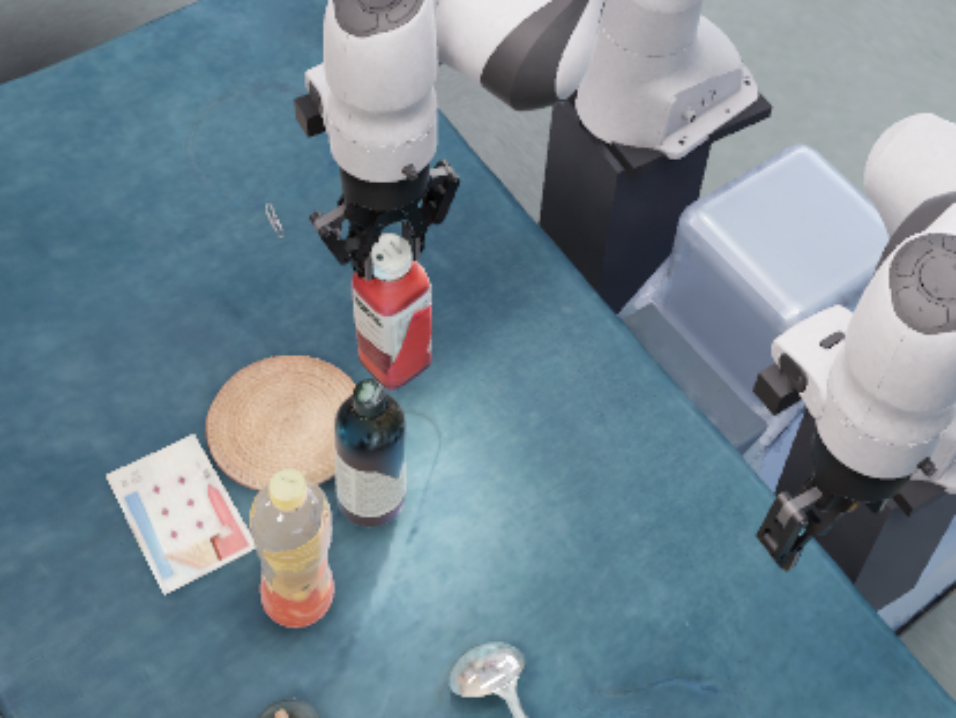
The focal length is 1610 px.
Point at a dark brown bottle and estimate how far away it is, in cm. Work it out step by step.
Pixel: (370, 469)
Edges: (334, 459), (406, 459)
Size in the image = 406 - 334 = 72 px
True size: about 6.5 cm
Depth = focal length * true size / size in the image = 1610 * 6.5 / 72 = 145.3 cm
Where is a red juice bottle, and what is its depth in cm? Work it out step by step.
Pixel: (389, 347)
Edges: (355, 330), (431, 322)
Size in the image = sqrt((431 - 355)^2 + (330 - 322)^2) = 76 px
True size: about 7.6 cm
Depth = focal length * true size / size in the image = 1610 * 7.6 / 76 = 161.0 cm
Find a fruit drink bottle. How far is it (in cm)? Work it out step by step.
Pixel: (294, 546)
Edges: (258, 557), (327, 550)
Size in the image = sqrt((327 - 258)^2 + (557 - 550)^2) = 69 px
True size: about 5.8 cm
Depth = focal length * true size / size in the image = 1610 * 5.8 / 69 = 135.3 cm
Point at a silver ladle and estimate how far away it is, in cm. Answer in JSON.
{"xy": [479, 668], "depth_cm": 142.2}
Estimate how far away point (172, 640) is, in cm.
145.1
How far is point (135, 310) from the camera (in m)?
1.671
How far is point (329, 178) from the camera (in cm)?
181.0
